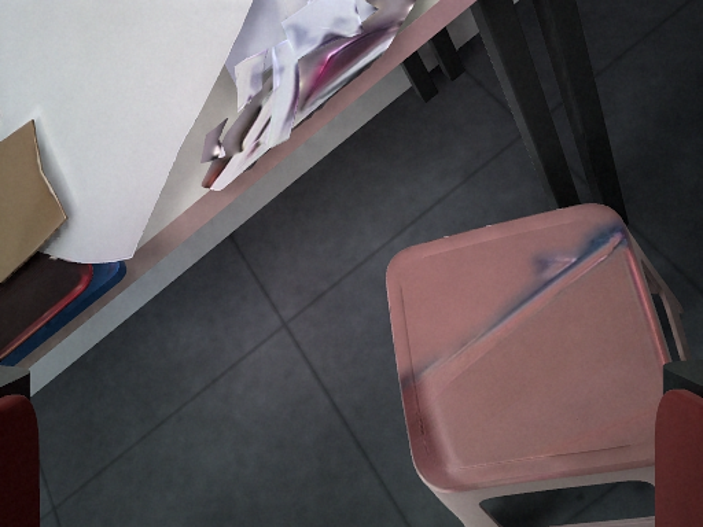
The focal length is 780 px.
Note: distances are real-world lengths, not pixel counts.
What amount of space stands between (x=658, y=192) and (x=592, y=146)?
0.992 feet

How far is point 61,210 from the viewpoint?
2.442ft

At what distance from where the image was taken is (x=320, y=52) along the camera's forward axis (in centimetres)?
70.2

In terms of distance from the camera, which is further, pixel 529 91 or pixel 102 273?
pixel 529 91

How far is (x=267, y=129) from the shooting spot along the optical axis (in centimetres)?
68.6

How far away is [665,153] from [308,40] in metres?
0.891

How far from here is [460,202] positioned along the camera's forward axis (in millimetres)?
1486

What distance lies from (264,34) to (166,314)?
3.377ft

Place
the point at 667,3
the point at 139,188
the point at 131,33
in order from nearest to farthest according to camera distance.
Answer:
the point at 139,188, the point at 131,33, the point at 667,3

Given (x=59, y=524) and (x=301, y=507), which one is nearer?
(x=301, y=507)

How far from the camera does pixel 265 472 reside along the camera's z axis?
1418mm

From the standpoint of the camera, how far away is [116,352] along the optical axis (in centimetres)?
167.9

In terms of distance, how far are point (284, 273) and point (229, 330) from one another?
0.520 feet

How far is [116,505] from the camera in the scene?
1.518 meters

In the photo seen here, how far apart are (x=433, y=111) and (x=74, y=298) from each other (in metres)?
1.029

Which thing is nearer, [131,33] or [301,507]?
[131,33]

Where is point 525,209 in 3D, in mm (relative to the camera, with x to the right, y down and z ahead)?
(316, -99, 1425)

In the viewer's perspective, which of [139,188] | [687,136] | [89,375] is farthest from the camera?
[89,375]

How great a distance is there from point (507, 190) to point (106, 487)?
3.180ft

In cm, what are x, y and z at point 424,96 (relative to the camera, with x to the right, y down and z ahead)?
(15.0, -34.1, 160.0)

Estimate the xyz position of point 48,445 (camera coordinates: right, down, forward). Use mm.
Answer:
(-637, 382, 1648)

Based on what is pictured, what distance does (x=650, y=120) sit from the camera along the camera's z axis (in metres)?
1.398

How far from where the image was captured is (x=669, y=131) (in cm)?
137.4
